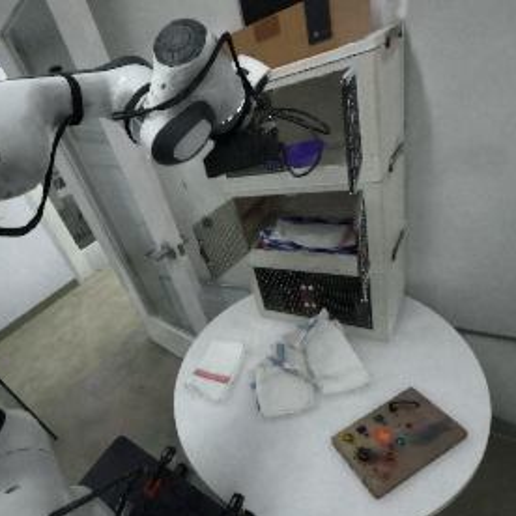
farther of the white towel at (328,339) and the board at (372,442): The white towel.
approx. length of the board at (372,442): 26.5 cm.
